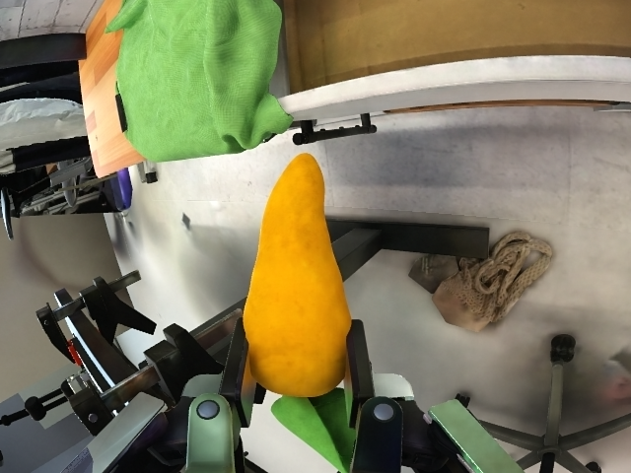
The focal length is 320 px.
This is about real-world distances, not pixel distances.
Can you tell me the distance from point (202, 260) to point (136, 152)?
3.875 feet

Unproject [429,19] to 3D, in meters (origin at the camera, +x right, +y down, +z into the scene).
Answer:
(0.083, -0.159, 0.187)

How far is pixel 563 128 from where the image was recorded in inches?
19.18

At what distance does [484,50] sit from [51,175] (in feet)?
3.989

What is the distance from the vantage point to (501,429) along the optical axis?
0.692 m

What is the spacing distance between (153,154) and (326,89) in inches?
8.29

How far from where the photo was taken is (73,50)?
0.339m

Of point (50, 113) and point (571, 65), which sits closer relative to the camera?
point (571, 65)

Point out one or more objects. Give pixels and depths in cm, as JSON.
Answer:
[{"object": "carrot plush toy", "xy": [306, 352], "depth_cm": 9.8}, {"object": "green towel", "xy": [177, 109], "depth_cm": 24.4}]

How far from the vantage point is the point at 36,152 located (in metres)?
0.695

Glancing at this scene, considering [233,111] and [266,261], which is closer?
[266,261]

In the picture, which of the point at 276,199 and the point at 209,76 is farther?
the point at 209,76

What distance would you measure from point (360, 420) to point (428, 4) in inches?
10.07

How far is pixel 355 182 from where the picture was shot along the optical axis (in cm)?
83.1

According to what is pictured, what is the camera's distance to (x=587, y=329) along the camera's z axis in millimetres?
562

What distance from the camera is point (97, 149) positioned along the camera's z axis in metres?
0.416

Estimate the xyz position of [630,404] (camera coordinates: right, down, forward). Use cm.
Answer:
(88.8, 47.4, 49.7)

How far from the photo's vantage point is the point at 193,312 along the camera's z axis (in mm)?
1725
